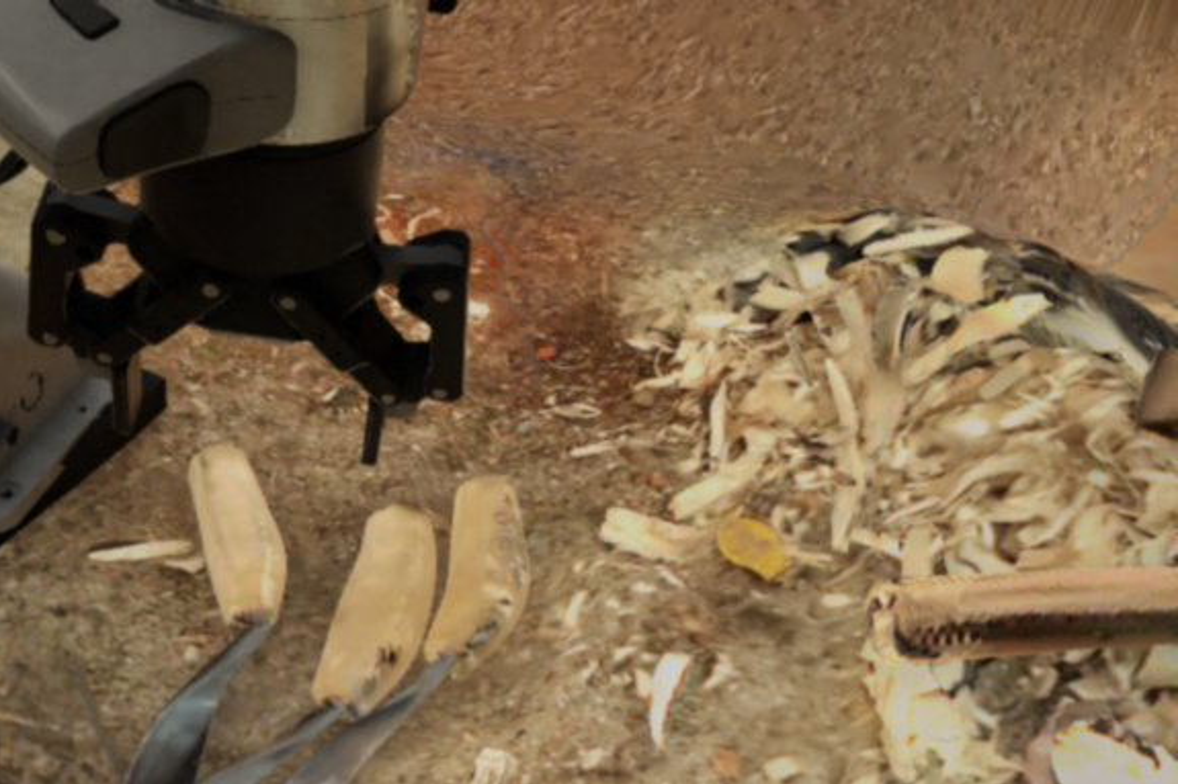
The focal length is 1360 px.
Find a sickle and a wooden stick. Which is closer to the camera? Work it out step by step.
Sickle: pixel (459, 633), depth ≈ 71.6 cm
Wooden stick: pixel (1023, 604), depth ≈ 61.8 cm
Comparison: 61.8 < 71.6
Answer: wooden stick
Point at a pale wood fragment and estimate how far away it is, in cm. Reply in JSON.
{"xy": [1082, 766], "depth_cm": 63.9}
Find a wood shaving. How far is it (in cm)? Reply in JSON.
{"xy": [894, 338], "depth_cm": 87.8}
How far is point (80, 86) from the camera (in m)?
0.33
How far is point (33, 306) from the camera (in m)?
0.46
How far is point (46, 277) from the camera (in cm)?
44.8
